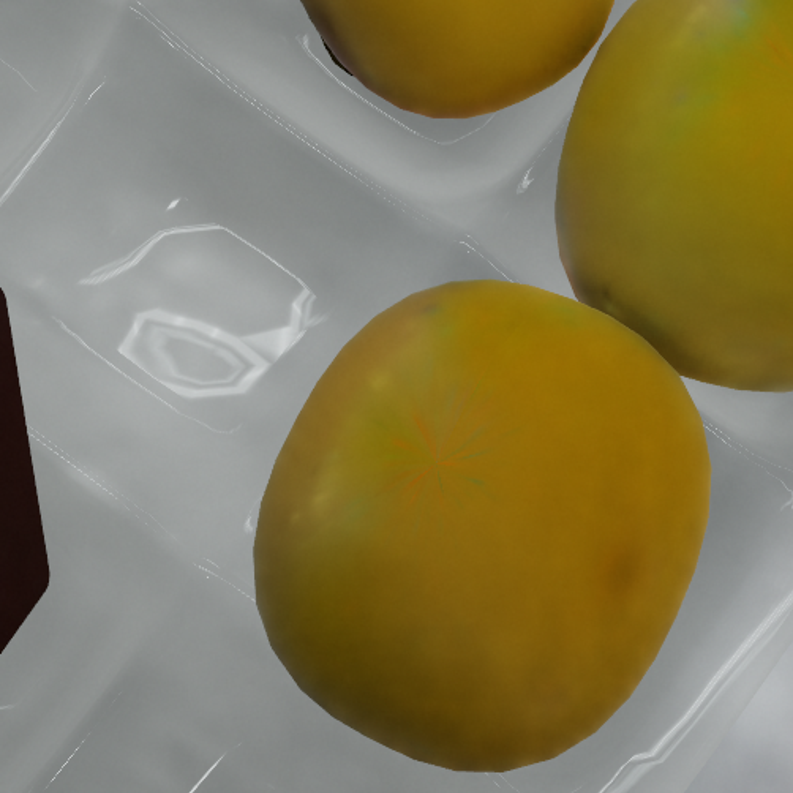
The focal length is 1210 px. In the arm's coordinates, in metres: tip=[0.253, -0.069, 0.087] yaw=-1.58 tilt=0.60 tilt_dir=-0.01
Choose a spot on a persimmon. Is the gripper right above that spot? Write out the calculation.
Persimmon: at (406, 583)
Going straight down, the gripper lands at: (525, 515)
Error right in the picture ≈ -0.011 m
Error up in the picture ≈ -0.006 m
Picture right, in the arm's axes = (cos(yaw), sin(yaw)) = (cos(-1.58), sin(-1.58)) = (-0.009, -1.000)
Picture up, in the arm's axes = (-sin(yaw), cos(yaw)) = (1.000, -0.009)
Move = error right × picture right + error up × picture up = -0.011 × (-0.009, -1.000) + (-0.006) × (1.000, -0.009) = (-0.006, 0.011) m
Target = tip + move = (0.253, -0.069) + (-0.006, 0.011) = (0.247, -0.058) m
Distance to move = √((-0.006)² + 0.011²) = 0.013 m
Lined up (within 0.02 m)? 0.013 < 0.02, so yes
